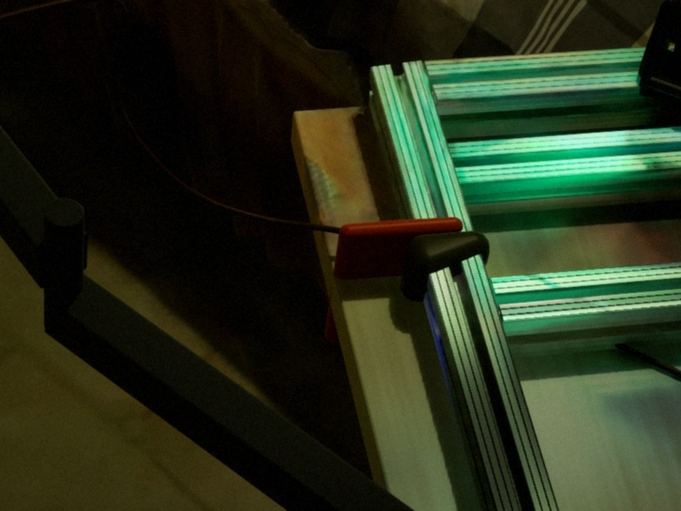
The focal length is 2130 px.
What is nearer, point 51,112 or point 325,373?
point 325,373

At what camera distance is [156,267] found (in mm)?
2290

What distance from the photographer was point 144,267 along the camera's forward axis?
2.288m

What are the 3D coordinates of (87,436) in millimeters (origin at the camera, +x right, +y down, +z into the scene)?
(-255, 182, 2140)

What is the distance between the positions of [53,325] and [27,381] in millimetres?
1333

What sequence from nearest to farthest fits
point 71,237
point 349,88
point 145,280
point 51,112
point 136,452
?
point 71,237
point 349,88
point 136,452
point 145,280
point 51,112

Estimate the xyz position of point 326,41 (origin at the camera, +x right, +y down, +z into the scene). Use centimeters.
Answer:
(-1.3, -19.8, 195.9)

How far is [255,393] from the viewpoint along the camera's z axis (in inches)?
86.35

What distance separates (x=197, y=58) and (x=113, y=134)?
1.088 ft

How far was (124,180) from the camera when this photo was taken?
2366 millimetres

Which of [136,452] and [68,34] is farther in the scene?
[68,34]

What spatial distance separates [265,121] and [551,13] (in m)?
0.399

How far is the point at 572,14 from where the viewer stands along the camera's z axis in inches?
68.34

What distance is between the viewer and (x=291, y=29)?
1.966 m

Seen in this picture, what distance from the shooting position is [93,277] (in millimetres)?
2272

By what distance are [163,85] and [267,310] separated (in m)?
0.264

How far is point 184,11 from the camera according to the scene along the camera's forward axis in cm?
205.9

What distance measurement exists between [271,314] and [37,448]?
29.7 centimetres

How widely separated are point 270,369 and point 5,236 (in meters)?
1.359

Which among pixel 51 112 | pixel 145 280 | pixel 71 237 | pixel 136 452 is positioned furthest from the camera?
pixel 51 112

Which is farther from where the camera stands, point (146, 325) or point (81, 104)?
point (81, 104)

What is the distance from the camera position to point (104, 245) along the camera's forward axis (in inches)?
90.64

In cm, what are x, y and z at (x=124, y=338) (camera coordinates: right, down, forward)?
(-8.6, 3.3, 84.8)
